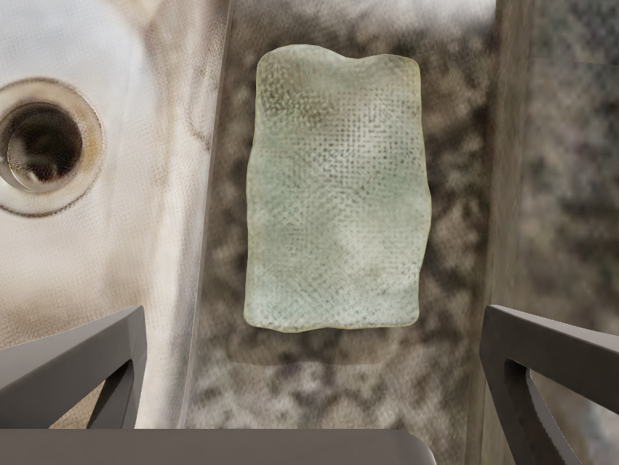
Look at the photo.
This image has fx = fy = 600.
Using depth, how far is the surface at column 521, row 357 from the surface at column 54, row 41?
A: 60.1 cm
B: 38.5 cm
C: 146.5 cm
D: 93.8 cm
B
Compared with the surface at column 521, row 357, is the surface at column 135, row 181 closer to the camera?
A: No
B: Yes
A
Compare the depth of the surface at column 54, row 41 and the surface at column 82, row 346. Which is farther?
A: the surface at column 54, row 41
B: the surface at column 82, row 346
A
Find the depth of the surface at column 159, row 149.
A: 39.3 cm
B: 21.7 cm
A
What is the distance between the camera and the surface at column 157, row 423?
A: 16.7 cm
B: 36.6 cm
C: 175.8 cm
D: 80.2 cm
B
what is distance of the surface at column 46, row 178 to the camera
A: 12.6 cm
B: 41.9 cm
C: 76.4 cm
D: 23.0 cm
B
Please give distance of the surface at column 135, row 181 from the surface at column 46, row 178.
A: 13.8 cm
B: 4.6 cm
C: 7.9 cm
C
